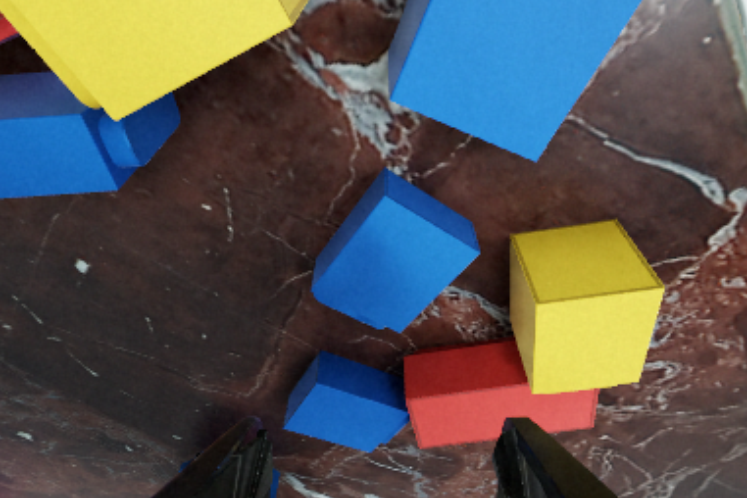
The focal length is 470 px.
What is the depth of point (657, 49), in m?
0.11
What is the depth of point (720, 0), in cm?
10.3
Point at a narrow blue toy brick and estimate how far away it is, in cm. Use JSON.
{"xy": [32, 136], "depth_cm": 8.7}
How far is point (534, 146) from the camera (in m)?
0.09
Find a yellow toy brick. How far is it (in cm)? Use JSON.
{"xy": [589, 332], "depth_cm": 12.5}
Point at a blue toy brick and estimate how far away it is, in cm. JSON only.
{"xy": [481, 4], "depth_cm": 7.5}
